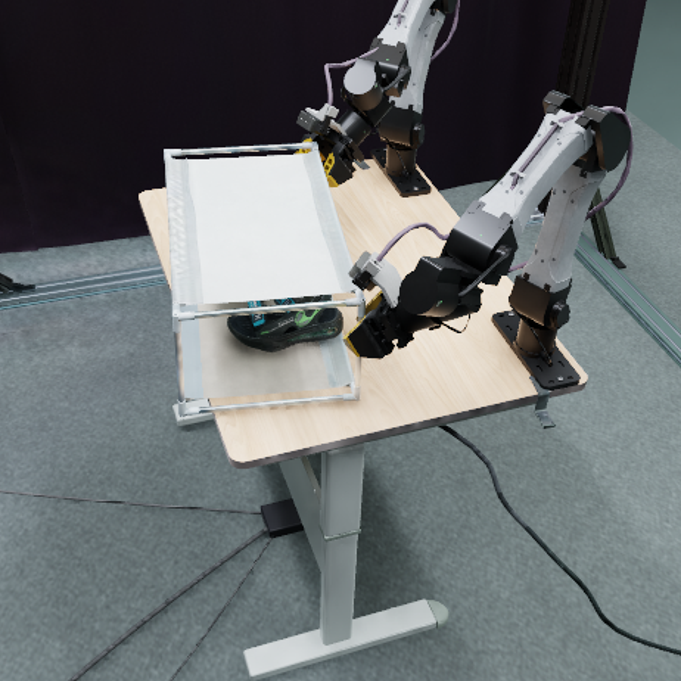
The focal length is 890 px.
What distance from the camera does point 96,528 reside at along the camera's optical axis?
197.2cm

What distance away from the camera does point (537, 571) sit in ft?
6.213

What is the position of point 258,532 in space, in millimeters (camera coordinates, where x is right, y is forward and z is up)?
(-180, 1948, -423)

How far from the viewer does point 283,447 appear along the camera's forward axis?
4.281ft

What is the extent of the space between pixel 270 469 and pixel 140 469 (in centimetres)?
30.6

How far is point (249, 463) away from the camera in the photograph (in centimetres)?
128.6

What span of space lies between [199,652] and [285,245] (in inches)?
33.75

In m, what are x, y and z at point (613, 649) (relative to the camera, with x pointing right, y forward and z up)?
(0.548, 1.746, -0.618)

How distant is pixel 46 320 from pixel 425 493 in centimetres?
121.1

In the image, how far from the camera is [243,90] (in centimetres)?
277.2

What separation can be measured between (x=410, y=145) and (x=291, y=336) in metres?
0.598

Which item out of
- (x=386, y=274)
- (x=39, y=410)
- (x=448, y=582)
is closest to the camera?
(x=386, y=274)

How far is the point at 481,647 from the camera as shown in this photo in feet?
5.728

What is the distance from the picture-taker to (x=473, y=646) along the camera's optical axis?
1.748 m

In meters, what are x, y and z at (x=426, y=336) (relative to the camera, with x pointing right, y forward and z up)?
(0.146, 1.513, 0.006)

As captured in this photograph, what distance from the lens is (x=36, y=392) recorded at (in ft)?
7.600

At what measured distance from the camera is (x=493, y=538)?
196.2 cm

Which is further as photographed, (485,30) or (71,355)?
(485,30)

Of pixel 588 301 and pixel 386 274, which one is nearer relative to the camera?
pixel 386 274

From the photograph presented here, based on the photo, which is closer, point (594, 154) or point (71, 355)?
point (594, 154)

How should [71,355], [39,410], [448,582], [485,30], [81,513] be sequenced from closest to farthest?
1. [448,582]
2. [81,513]
3. [39,410]
4. [71,355]
5. [485,30]

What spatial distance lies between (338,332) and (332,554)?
1.272ft

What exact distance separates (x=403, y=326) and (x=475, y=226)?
0.169 m
